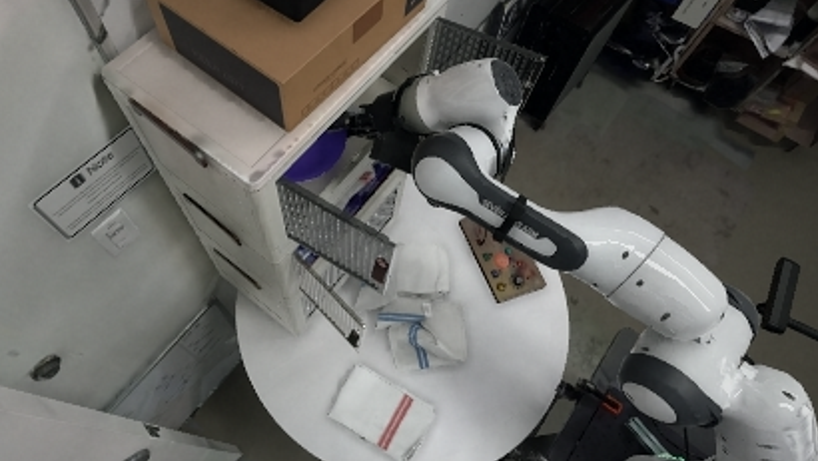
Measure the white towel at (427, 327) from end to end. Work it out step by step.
Real size ~ 21.5 cm
Edge pixels: (387, 333), (464, 323)
Size in pixels = sqrt((464 - 387)**2 + (333 - 323)**2) = 78 px
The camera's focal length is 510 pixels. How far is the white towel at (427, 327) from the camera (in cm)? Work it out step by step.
Depth = focal length * real size / size in pixels = 510 * 21.5 / 78 = 140.6 cm
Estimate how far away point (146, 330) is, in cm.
136.7
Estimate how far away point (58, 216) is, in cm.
86.6
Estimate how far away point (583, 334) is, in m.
2.129
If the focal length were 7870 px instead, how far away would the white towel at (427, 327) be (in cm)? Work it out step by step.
Depth = focal length * real size / size in pixels = 7870 * 21.5 / 78 = 2169.3 cm
